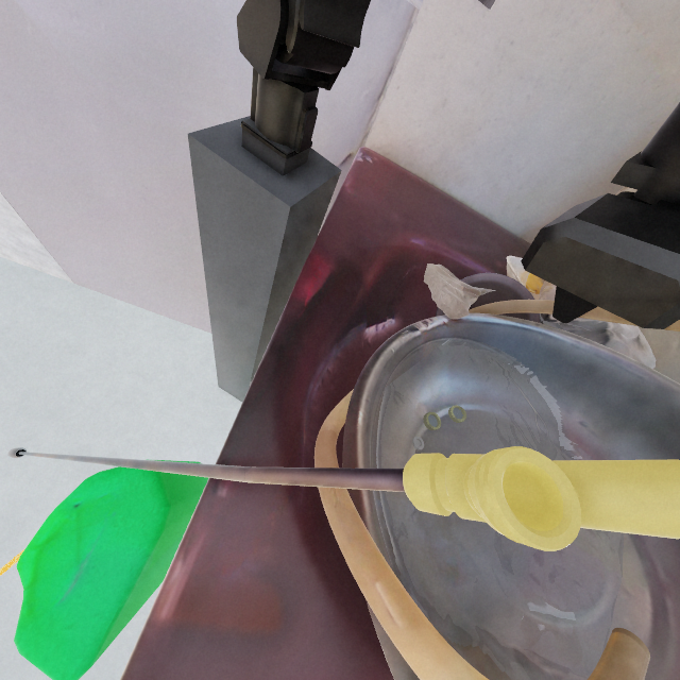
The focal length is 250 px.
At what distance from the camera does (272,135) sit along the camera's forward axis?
28.6cm

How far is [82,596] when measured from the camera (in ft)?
0.88

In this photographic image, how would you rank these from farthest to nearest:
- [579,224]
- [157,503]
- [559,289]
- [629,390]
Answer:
[157,503]
[629,390]
[559,289]
[579,224]

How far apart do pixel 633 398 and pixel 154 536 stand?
0.58 metres

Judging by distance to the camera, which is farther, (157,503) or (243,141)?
(157,503)

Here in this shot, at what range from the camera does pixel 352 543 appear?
11.5 cm

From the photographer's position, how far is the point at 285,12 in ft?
0.64

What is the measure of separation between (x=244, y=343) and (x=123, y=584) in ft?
1.45

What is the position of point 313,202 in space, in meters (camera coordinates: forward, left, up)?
(0.350, 0.037, 0.193)

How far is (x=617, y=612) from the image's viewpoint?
197 mm

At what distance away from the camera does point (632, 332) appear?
0.31 metres

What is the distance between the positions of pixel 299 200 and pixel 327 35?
0.437 ft

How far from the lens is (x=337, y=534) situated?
121mm

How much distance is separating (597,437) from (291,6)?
1.670 feet

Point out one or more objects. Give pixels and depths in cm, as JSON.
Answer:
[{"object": "crumpled grey-beige scrap", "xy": [455, 290], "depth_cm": 28.4}, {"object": "tan rubber hose", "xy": [377, 590], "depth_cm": 10.2}, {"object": "yellow tube", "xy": [647, 496], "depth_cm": 4.7}]

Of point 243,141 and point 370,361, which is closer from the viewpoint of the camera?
point 370,361

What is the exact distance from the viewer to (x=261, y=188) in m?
0.29

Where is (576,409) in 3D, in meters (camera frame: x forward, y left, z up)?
(0.303, -0.288, -0.085)
